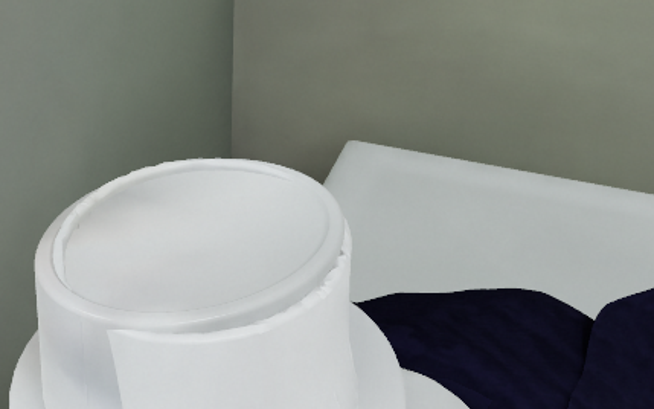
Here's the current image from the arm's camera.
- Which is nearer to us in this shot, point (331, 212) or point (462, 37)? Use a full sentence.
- Checking point (331, 212) against point (462, 37), the one with less depth is point (331, 212).
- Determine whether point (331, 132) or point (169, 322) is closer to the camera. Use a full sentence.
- Of point (169, 322) and point (331, 132), the one nearer the lens is point (169, 322).
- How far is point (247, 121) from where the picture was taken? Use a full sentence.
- The range from the camera to point (247, 121) is 99.6 cm.
